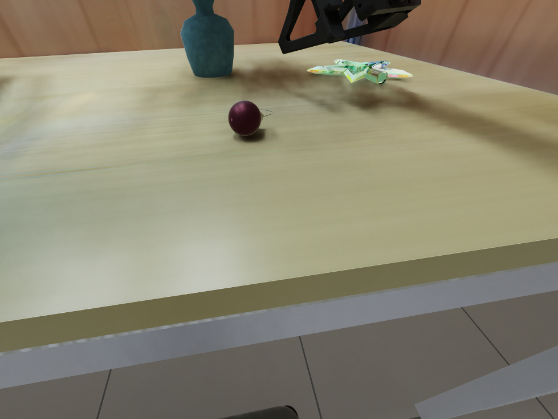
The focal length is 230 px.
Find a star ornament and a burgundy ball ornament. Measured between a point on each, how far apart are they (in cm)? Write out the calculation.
Star ornament: at (351, 69), depth ≈ 33.4 cm
Burgundy ball ornament: at (247, 113), depth ≈ 17.7 cm
Gap across the image ≈ 19.2 cm
Depth gap = 33.4 - 17.7 = 15.7 cm
Distance = sqrt(gap across the image^2 + depth gap^2) = sqrt(19.2^2 + 15.7^2) = 24.8 cm
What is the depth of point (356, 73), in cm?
30.9
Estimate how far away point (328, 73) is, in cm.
34.9
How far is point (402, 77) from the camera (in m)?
0.318
